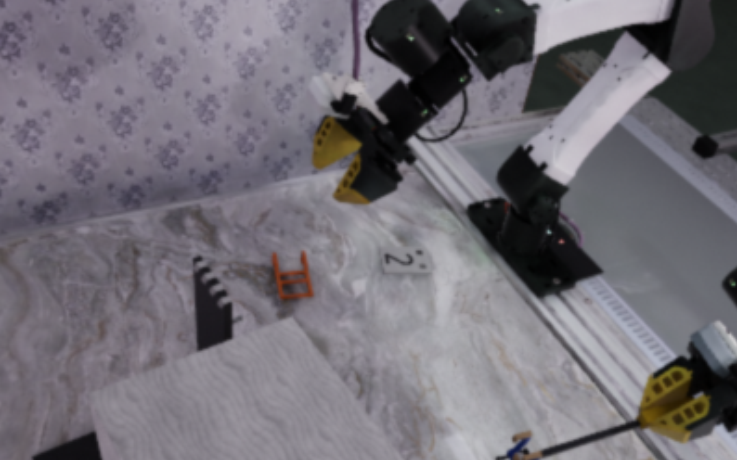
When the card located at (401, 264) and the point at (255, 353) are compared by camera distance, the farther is the card located at (401, 264).
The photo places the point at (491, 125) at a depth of 137 cm.
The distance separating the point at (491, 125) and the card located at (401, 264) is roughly 43 cm.
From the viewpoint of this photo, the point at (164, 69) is 105 cm away.
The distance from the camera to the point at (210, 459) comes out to 57 cm.
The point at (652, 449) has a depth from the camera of 88 cm.
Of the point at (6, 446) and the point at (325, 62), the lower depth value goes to the point at (6, 446).
